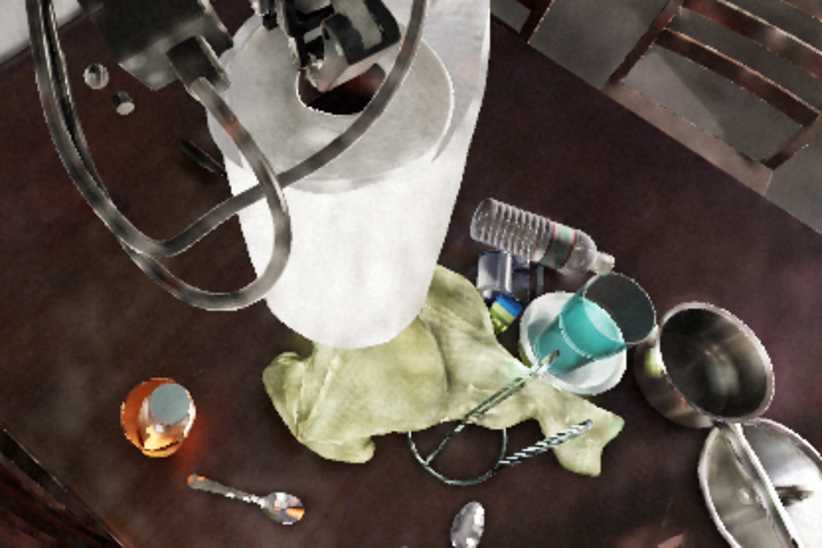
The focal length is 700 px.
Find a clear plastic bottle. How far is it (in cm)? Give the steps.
Location: (524, 230)
Opposite edges: (474, 214), (600, 263)
Apparent span = sqrt((600 - 474)^2 + (263 - 214)^2) = 135 px
Physical span: about 18.3 cm
Depth = focal length * physical span / apparent span = 700 * 18.3 / 135 = 94.9 cm
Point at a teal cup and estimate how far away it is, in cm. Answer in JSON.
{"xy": [601, 303], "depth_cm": 86.5}
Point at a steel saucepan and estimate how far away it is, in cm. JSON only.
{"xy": [682, 366], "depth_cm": 94.8}
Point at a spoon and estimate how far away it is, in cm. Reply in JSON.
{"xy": [465, 539], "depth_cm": 79.6}
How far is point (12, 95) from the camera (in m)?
1.019
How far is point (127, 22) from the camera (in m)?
0.191
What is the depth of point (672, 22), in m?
1.648
